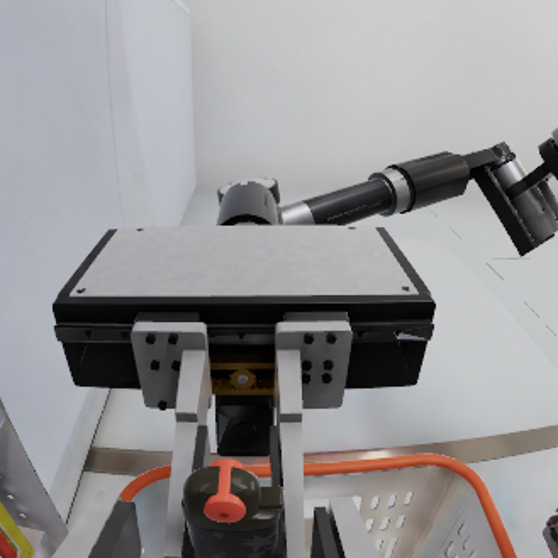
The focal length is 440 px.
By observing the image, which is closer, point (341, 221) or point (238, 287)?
point (238, 287)

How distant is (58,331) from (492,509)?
1.209ft

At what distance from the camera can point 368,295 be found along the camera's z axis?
0.168 metres

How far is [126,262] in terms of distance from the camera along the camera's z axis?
191 mm

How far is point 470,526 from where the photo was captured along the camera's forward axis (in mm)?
337

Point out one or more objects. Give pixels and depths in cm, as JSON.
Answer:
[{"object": "white basket", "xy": [433, 492], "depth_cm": 38.3}]

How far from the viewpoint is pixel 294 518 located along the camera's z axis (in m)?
0.098

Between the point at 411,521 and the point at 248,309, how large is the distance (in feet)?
1.192

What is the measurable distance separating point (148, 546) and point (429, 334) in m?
0.341

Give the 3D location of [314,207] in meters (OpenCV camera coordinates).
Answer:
(0.032, -0.063, 0.383)

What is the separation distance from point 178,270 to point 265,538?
0.405 feet

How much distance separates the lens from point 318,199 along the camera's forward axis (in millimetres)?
390

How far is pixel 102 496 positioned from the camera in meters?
0.066

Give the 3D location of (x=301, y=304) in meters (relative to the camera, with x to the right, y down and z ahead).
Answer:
(0.008, 0.009, 0.162)

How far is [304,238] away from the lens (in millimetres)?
219

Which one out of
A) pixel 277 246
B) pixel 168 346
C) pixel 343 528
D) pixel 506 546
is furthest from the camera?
pixel 506 546

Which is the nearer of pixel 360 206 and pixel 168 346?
pixel 168 346

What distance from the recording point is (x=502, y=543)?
28.7 cm
